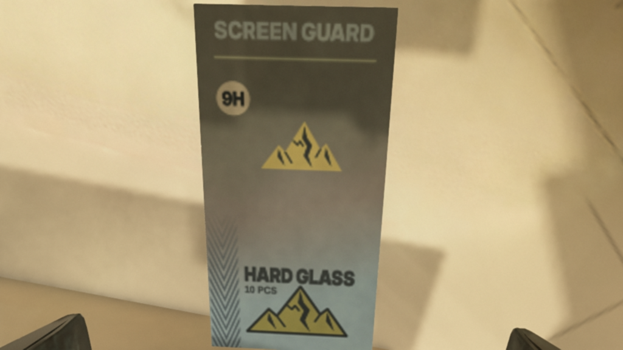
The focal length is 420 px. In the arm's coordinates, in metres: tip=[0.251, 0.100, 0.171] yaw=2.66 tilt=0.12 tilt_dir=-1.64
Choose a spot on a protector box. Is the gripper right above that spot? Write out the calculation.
Protector box: at (285, 269)
Spot straight below the gripper: (315, 185)
Offset right in the picture ≈ -0.014 m
Offset up in the picture ≈ -0.048 m
Picture right, in the arm's axes = (cos(yaw), sin(yaw)) = (cos(2.66), sin(2.66)) = (-0.886, 0.463)
Picture up, in the arm's axes = (-sin(yaw), cos(yaw)) = (-0.463, -0.886)
Move = offset right * picture right + offset up * picture up = -0.014 * (-0.886, 0.463) + (-0.048) * (-0.463, -0.886) = (0.035, 0.036) m
Target = tip + move = (0.251, 0.100) + (0.035, 0.036) = (0.286, 0.136) m
Distance to move = sqrt(0.035^2 + 0.036^2) = 0.050 m
Lined up (within 0.02 m)? 0.050 >= 0.02, so no
